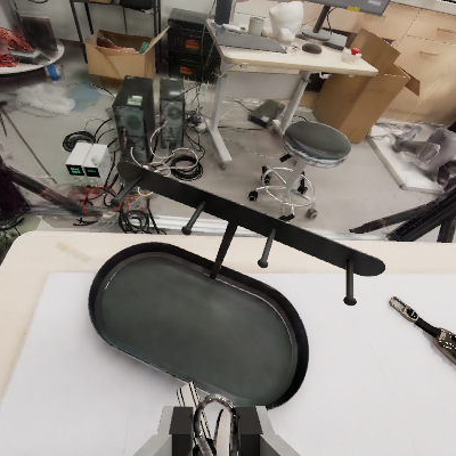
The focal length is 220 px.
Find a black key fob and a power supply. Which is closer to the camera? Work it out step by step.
Black key fob: pixel (445, 342), depth ≈ 32.9 cm
Power supply: pixel (100, 154), depth ≈ 121.4 cm
Comparison: 32.9 < 121.4
Answer: black key fob
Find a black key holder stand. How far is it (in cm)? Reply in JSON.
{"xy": [181, 338], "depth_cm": 29.9}
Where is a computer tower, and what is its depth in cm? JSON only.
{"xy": [131, 105], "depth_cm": 119.3}
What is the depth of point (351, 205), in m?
1.48
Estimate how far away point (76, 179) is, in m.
1.21
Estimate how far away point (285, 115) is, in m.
1.72
